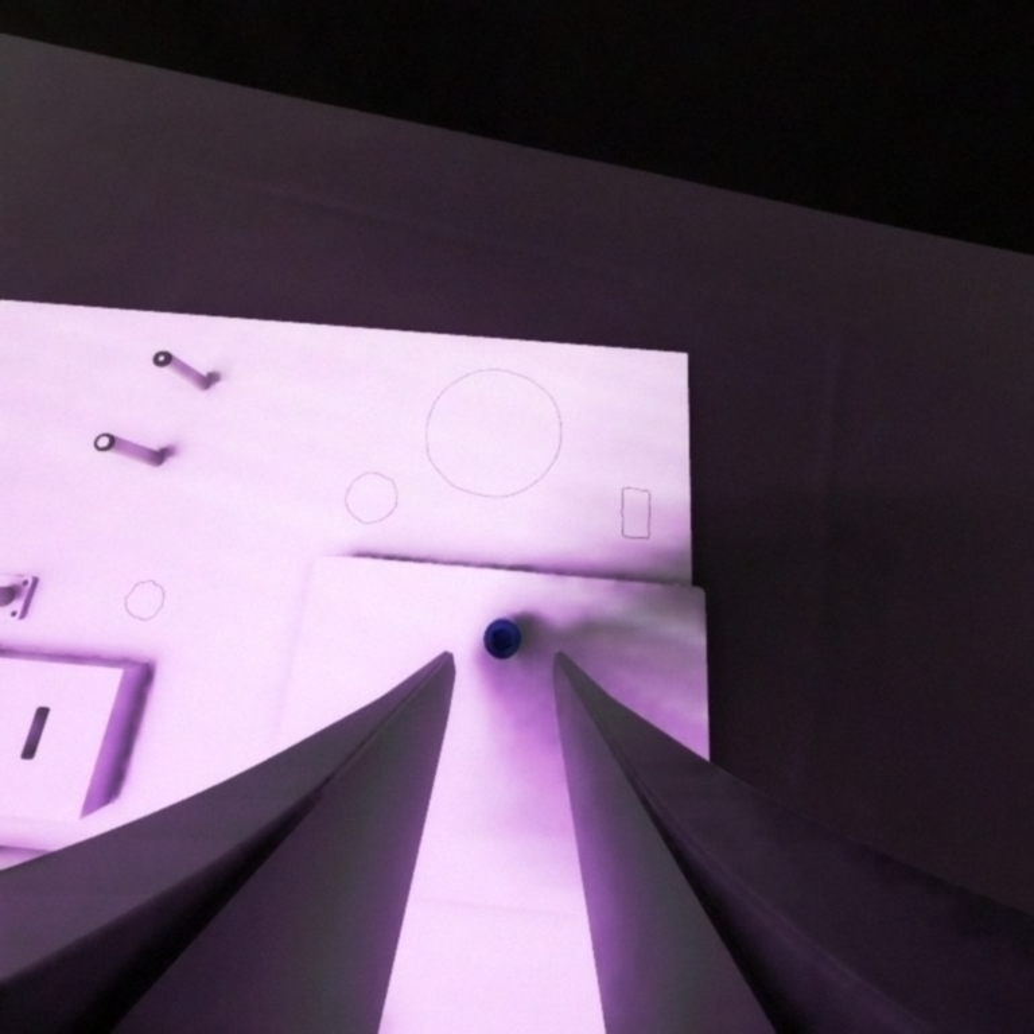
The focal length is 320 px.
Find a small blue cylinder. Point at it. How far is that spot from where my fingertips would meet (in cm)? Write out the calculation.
Where the fingertips would meet: pixel (503, 663), depth: about 10.4 cm
Small blue cylinder: pixel (502, 633), depth: about 10.9 cm
Forward = object depth - fingertip depth = 10.9 - 10.4 = 0.5 cm
Right of the fingertips: about -0.1 cm
Down from the fingertips: about -0.7 cm
Total distance = sqrt(forward^2 + right^2 + down^2) = sqrt(0.5^2 + (-0.1)^2 + (-0.7)^2) = 0.9 cm
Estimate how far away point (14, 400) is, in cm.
15.1
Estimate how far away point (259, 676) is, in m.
0.128
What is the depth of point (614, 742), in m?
0.048
